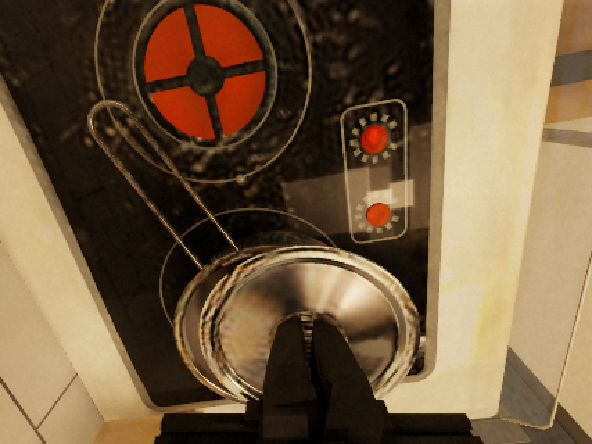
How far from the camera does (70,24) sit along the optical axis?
11.3cm

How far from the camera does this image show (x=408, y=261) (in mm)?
165

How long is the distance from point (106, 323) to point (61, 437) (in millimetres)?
74

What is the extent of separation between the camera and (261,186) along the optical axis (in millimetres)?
144

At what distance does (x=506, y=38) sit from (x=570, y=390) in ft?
5.383

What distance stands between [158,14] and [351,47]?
7.9cm

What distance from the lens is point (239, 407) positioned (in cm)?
20.6

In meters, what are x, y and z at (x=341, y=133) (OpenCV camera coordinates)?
(0.020, -0.040, 0.137)

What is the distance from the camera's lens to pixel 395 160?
0.472 feet

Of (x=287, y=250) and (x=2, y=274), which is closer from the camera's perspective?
(x=287, y=250)

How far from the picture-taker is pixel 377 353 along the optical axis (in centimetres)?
14.1

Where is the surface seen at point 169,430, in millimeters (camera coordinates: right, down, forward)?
(-41, 67, 92)

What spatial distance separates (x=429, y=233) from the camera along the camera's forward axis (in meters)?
0.160

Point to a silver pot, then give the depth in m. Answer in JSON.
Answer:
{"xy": [214, 268], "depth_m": 0.125}

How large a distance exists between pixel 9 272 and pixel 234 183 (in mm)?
136

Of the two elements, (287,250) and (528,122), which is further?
(528,122)

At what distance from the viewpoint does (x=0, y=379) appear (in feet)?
0.452

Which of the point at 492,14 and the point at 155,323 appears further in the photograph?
the point at 155,323
